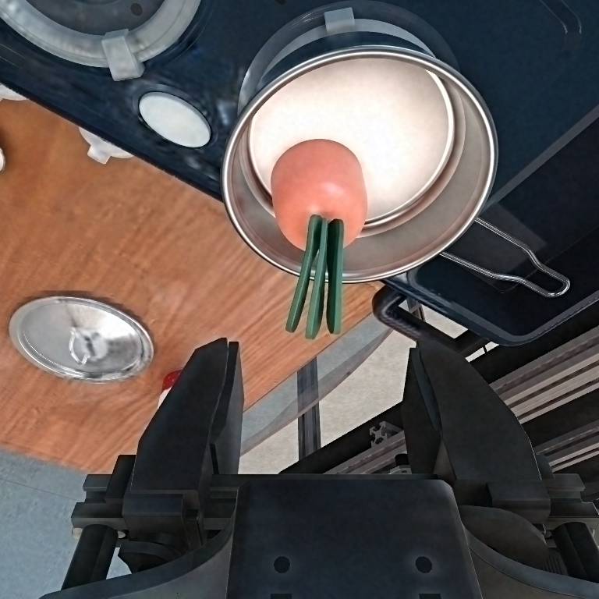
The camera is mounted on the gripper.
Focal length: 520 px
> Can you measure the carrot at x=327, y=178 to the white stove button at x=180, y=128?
around 6.8 centimetres
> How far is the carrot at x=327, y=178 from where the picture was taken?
around 18.6 centimetres
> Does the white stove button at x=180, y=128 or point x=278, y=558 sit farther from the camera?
the white stove button at x=180, y=128
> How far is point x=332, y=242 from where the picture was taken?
around 18.0 centimetres
